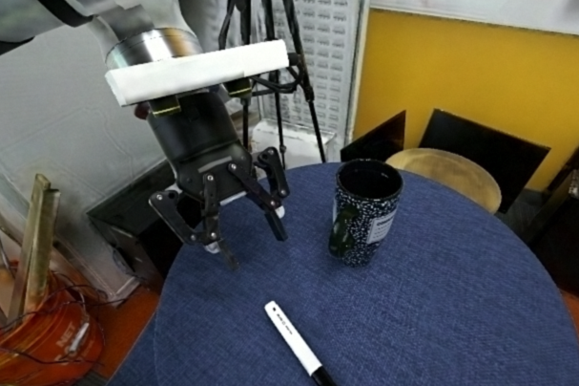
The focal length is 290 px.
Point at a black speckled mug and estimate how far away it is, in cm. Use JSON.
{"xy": [371, 196], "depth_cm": 43.5}
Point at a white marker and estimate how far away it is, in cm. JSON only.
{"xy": [282, 328], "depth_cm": 36.6}
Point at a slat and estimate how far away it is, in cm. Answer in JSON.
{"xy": [35, 276], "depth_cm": 75.1}
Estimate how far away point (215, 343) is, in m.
0.365
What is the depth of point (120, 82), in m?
0.180
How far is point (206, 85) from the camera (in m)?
0.214
